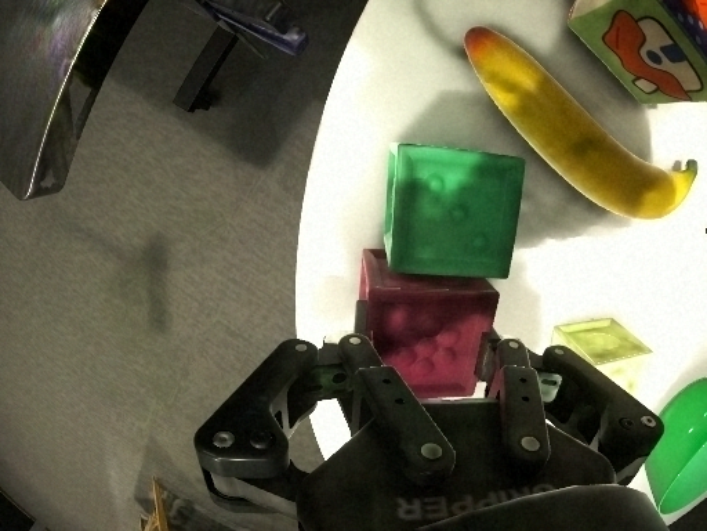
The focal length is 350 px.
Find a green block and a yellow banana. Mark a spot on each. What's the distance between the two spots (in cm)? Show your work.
Green block: pixel (450, 227), depth ≈ 14.1 cm
Yellow banana: pixel (548, 112), depth ≈ 13.9 cm
Offset in the image plane ≈ 7.8 cm
Depth offset = 14.1 - 13.9 = 0.2 cm
Distance = sqrt(offset in the image plane^2 + depth offset^2) = sqrt(7.8^2 + 0.2^2) = 7.8 cm
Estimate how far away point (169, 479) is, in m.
1.37
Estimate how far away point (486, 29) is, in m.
0.14
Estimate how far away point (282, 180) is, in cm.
91.9
